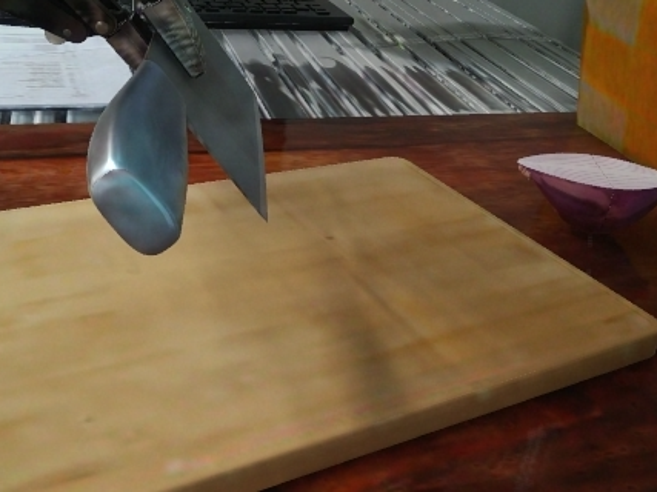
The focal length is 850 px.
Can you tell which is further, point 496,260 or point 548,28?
point 548,28

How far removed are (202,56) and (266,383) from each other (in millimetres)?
142

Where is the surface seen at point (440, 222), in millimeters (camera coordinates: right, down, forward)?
(67, -14, 506)

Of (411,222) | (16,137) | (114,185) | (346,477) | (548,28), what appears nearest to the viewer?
(114,185)

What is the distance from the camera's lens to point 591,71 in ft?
2.330

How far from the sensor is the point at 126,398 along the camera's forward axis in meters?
0.334

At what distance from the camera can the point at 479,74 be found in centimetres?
86.5

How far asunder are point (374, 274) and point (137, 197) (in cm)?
23.4

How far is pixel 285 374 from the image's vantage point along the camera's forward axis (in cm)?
35.8

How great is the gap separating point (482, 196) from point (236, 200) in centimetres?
18.4

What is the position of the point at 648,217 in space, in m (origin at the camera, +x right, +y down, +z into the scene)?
(0.221, -0.020, 0.588)

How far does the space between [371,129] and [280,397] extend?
0.380 m

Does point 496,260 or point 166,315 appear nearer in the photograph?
point 166,315

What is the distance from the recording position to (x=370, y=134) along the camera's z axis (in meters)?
0.677

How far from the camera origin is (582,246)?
21.14 inches

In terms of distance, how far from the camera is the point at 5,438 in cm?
30.7

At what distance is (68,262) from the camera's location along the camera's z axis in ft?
1.387
